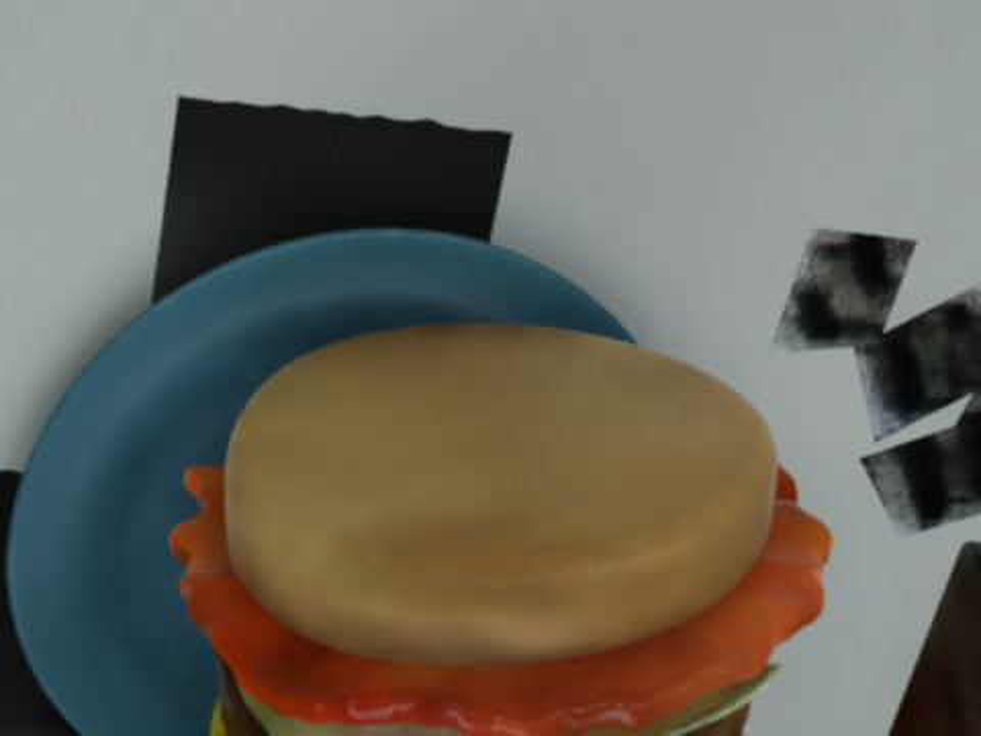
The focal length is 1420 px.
**Tell me which way, left or right, the TCP should go for the point at x=710, y=129.
a: right b: left**
a

**Please estimate how far the point at x=710, y=129 lies ahead of the gripper tips along its pointing axis.
a: 11 cm b: 6 cm c: 2 cm d: 4 cm**
a

**What forward distance along the gripper's pointing direction separates the fingertips from the point at x=5, y=74?
a: 10 cm b: 15 cm**
a

**Please estimate how far the point at x=971, y=119 lies ahead of the gripper tips along its pointing axis.
a: 2 cm b: 12 cm c: 6 cm d: 3 cm**
b

**Is the pointing axis of your fingers within 2 cm of the point at x=5, y=74?
a: No b: Yes**
a

**How far should the hand move laterally to line up with the point at x=971, y=119?
a: 10 cm left b: 10 cm right**
b

